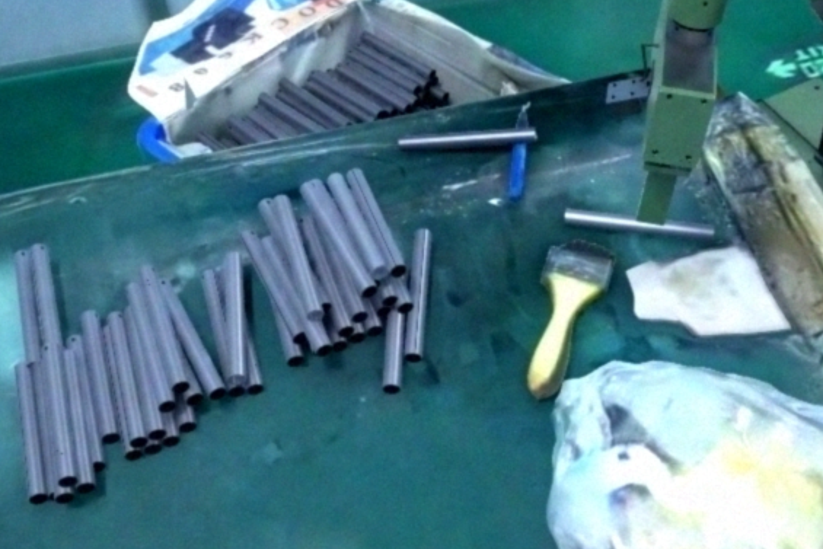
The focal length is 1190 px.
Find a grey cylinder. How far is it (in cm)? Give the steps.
Location: (697, 229)
Opposite edges: (565, 216), (713, 233)
Span in pixels = √((713 − 565)² + (233 − 216)²) = 149 px
Physical span ≈ 13.9 cm
Distance from the camera = focal length × physical span ÷ span in pixels = 1190 × 13.9 ÷ 149 = 111.0 cm
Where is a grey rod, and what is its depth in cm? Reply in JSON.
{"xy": [367, 243], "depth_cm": 105.5}
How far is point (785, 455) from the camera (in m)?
0.871
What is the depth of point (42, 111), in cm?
251.5
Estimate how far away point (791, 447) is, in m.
0.876
